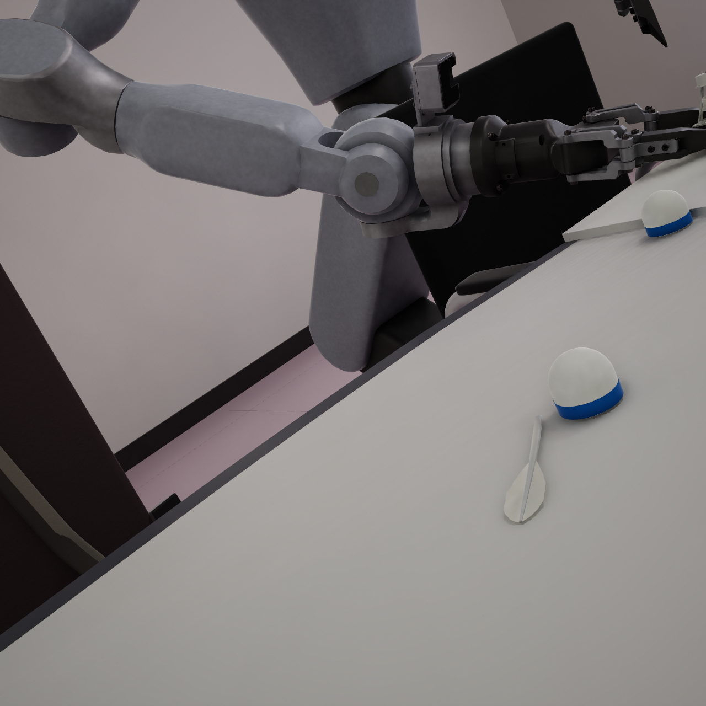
Question: Does the surface at 514,49 or the white feather located at 524,506 sit farther from the camera?
Answer: the surface at 514,49

Question: From the surface at 647,208, how far is the white feather located at 524,506? (Unit: centimetres) No need to be exact.
Answer: 27 centimetres

Question: Tell me the distance from the viewpoint to the surface at 647,208. (Unit: centimetres) No need to be exact.
Answer: 49 centimetres

